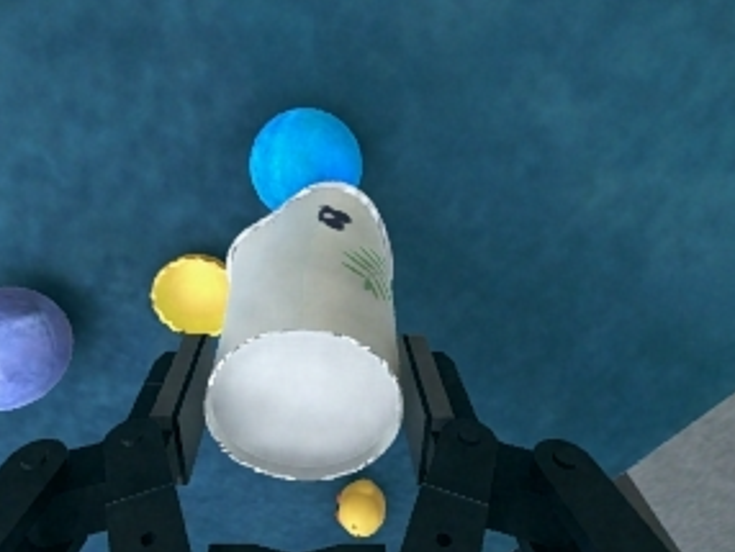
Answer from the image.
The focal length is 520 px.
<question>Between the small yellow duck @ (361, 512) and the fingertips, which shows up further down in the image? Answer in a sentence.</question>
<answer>In the image, the small yellow duck @ (361, 512) appears further down.</answer>
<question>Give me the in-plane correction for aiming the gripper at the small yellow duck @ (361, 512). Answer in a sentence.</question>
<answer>The alignment correction needed for the small yellow duck @ (361, 512) in the gripper's own frame is 32 millimeters to the right and 193 millimeters down.</answer>
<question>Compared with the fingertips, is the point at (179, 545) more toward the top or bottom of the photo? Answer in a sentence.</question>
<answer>The point at (179, 545) is closer to the bottom edge than the fingertips.</answer>
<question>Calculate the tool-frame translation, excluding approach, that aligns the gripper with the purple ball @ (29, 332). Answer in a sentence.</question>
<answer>In the gripper's frame, pointing the fingers straight at the purple ball @ (29, 332) calls for a shift of 134 millimeters to the left and 44 millimeters down.</answer>
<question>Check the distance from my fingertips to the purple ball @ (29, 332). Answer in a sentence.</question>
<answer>The distance separating the purple ball @ (29, 332) from the fingertips is 164 millimeters.</answer>
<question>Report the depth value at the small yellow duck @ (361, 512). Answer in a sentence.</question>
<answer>From the look of it, the small yellow duck @ (361, 512) is 330 millimeters from the camera.</answer>
